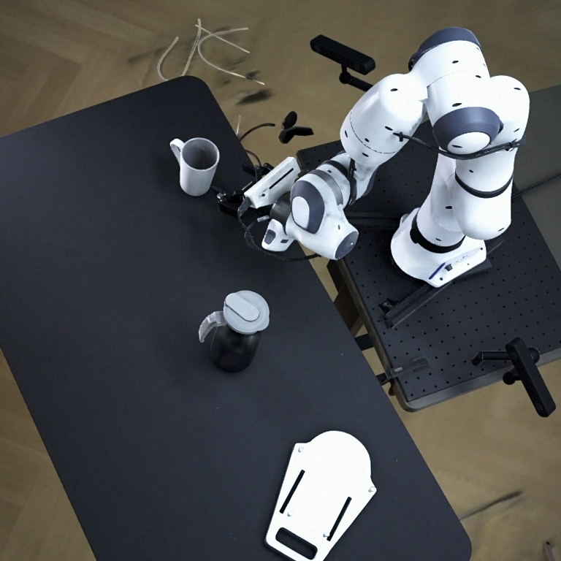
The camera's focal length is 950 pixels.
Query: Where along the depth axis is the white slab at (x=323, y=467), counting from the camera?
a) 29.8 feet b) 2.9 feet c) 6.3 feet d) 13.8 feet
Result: c
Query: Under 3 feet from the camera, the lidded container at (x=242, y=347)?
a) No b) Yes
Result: a
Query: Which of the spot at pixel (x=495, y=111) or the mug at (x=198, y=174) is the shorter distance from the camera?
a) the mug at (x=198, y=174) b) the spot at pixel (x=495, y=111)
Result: b
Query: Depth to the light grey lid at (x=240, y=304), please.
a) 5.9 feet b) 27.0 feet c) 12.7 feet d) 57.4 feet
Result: a
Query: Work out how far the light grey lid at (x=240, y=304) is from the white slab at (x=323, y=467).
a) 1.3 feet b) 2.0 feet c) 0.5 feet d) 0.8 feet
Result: a
